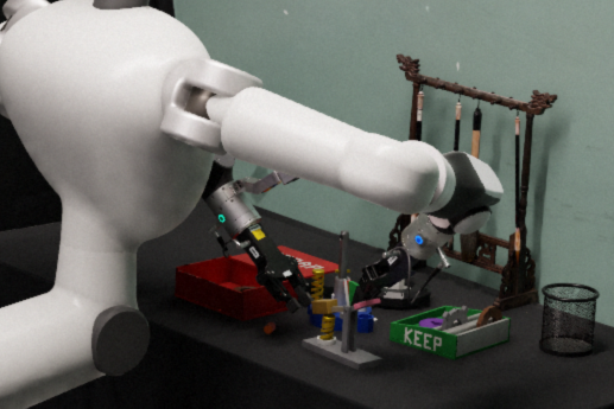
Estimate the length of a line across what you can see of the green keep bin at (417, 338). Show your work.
Physical span ~ 19.1 cm
Opposite edges: (390, 324), (509, 341)
Span in pixels = sqrt((509 - 390)**2 + (341 - 324)**2) = 120 px
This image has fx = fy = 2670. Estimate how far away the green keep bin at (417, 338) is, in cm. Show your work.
Depth = focal length * physical span / span in pixels = 2670 * 19.1 / 120 = 425.0 cm
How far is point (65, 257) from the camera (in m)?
3.857
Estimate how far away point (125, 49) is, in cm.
368.5
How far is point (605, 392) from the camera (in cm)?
400.5
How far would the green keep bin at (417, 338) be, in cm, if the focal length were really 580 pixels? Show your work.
Depth = focal length * physical span / span in pixels = 580 * 19.1 / 120 = 92.3 cm
